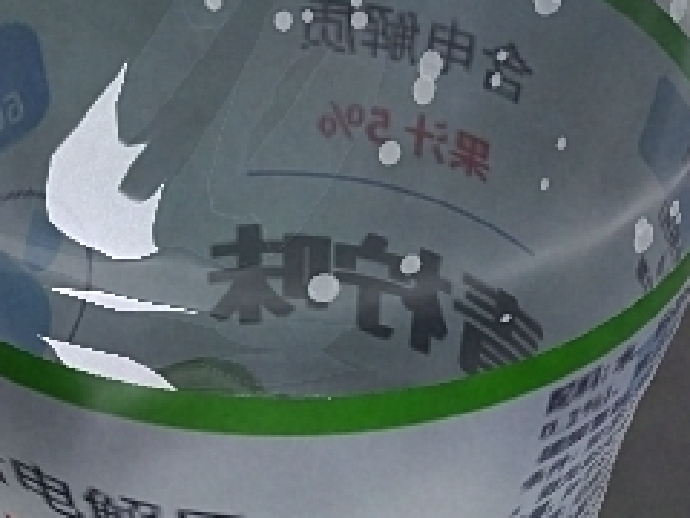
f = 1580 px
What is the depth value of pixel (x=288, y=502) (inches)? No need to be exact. 4 in.
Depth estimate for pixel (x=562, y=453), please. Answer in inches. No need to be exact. 4 in.
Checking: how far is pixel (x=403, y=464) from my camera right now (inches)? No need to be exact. 4 in.
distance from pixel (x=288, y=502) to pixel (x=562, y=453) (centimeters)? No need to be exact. 2 cm.
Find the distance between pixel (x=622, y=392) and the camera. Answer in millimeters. 111 mm.
